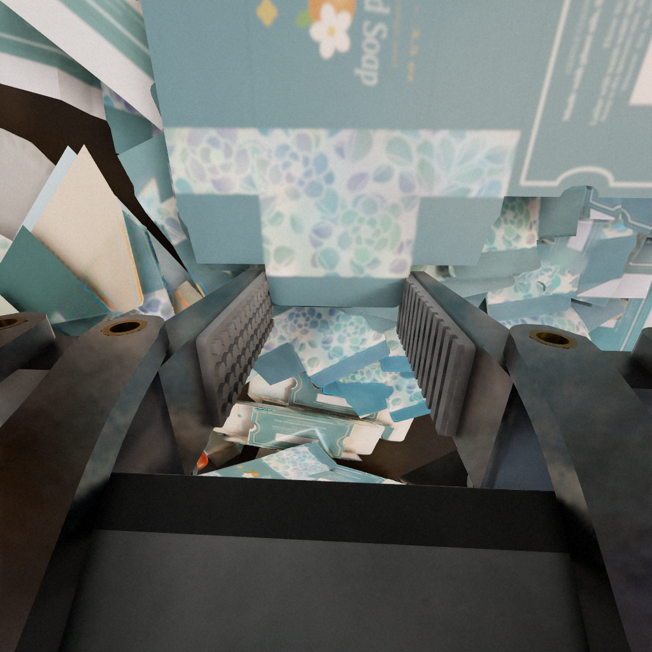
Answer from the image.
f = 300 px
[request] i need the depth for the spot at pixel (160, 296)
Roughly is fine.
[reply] The distance from the camera to the spot at pixel (160, 296) is 15cm.
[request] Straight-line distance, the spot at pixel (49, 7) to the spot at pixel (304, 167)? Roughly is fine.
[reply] The direct distance between the spot at pixel (49, 7) and the spot at pixel (304, 167) works out to 11cm.
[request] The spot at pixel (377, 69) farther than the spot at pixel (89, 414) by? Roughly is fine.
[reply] The offset in depth of the spot at pixel (377, 69) relative to the spot at pixel (89, 414) is 5cm.
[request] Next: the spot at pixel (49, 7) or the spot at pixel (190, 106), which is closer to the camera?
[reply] For the spot at pixel (49, 7) versus the spot at pixel (190, 106), closer to the camera is the spot at pixel (190, 106).
